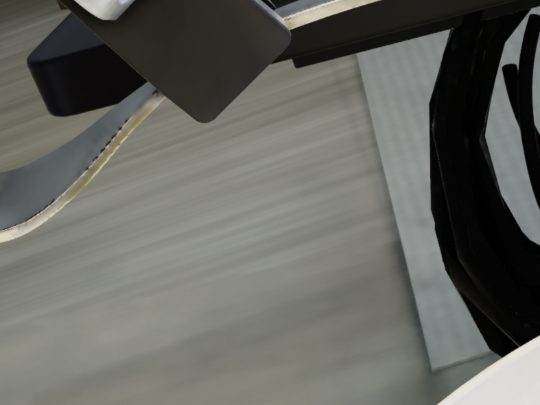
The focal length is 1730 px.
Operator: Is it the spot at pixel <436, 361> or the spot at pixel <103, 27> that's farther from the camera? Reply in plain English.
Robot: The spot at pixel <436, 361> sits farther back.
Operator: Say how far the spot at pixel <246, 51> is from the spot at pixel <272, 21>. Use centimetres. Reply in plain English.
Robot: approx 0.6 cm
Operator: How much distance separates the camera from the spot at pixel <246, 51>? Use centimetres. Reply in plain English.
Robot: It's 28.3 cm away.
